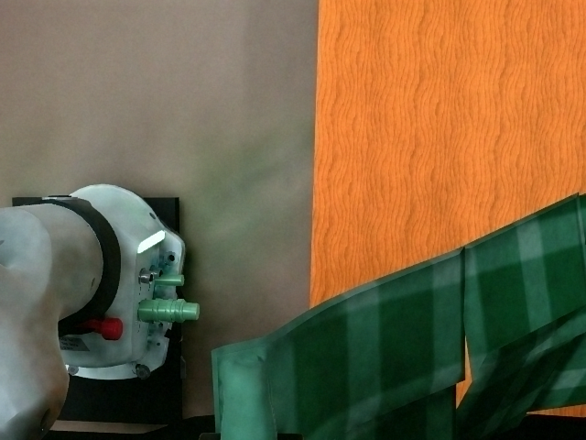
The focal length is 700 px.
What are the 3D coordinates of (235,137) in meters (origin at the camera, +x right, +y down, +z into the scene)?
(-0.065, -0.094, 0.800)

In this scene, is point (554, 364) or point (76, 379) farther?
point (76, 379)

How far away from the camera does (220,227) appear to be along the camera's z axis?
81.0 cm

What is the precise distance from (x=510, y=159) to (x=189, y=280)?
38.3 cm

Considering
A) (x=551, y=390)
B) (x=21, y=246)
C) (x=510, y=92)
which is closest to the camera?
(x=551, y=390)

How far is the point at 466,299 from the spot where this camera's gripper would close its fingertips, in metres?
0.106

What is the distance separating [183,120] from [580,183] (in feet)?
1.414

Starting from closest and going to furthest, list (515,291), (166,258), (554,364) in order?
1. (515,291)
2. (554,364)
3. (166,258)

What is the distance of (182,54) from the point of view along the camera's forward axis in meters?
0.800

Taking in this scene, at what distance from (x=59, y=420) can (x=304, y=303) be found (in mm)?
325

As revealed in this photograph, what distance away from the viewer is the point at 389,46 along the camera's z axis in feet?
2.244

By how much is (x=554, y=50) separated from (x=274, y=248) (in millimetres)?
360

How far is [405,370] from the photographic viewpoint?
0.211 m

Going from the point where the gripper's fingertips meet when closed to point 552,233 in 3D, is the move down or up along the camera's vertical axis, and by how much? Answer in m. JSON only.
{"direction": "up", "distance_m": 0.053}

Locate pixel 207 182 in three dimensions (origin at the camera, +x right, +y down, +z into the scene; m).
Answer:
(-0.099, -0.043, 0.808)

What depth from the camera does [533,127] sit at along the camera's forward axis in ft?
2.209

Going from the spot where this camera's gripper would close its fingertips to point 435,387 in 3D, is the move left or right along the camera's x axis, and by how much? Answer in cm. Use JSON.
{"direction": "right", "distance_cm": 5.5}

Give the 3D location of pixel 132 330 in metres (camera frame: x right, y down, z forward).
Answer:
(-0.169, 0.116, 0.737)

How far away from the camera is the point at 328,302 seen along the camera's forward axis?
0.614ft

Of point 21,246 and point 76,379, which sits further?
point 76,379

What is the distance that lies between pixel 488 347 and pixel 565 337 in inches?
1.91

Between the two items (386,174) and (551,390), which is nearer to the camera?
(551,390)

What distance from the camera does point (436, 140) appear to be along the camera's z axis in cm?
68.5

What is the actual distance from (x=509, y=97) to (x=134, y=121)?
1.366 ft

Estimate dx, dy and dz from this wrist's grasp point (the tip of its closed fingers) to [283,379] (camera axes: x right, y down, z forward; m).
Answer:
(0.007, -0.021, 0.006)

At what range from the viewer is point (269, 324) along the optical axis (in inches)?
31.94

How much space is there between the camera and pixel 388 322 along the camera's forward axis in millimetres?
205
